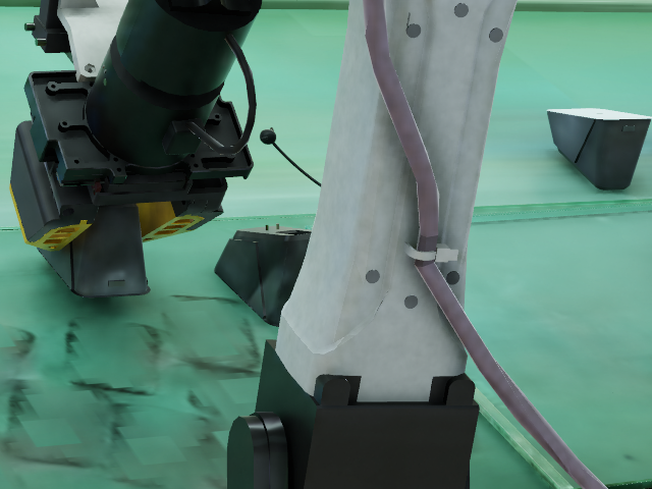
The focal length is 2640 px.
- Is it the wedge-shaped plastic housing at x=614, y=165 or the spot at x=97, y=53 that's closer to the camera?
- The spot at x=97, y=53
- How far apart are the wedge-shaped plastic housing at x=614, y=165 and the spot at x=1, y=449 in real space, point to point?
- 0.55 metres
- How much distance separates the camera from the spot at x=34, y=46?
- 1.68 metres
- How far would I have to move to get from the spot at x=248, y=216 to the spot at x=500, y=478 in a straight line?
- 0.27 metres
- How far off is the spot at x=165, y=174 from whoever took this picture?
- 1.28 metres
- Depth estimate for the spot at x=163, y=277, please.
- 1.39 metres
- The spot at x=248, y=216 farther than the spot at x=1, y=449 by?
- 0.26 metres
